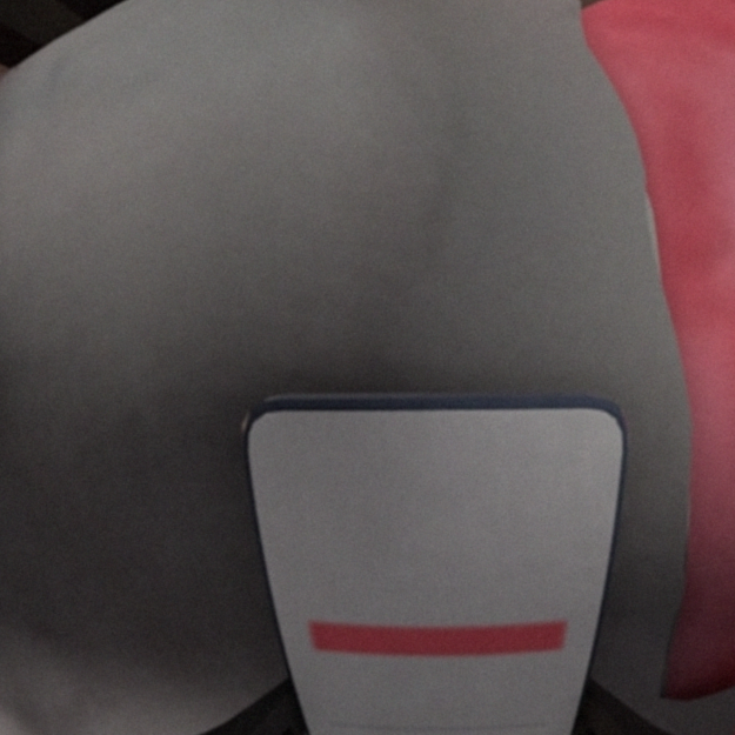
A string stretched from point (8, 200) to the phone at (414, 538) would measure 19 centimetres.
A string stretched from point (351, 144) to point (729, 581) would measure 20 centimetres.
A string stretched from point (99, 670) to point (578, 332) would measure 24 centimetres.
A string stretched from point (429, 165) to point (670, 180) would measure 7 centimetres.
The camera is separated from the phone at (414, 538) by 8 centimetres.
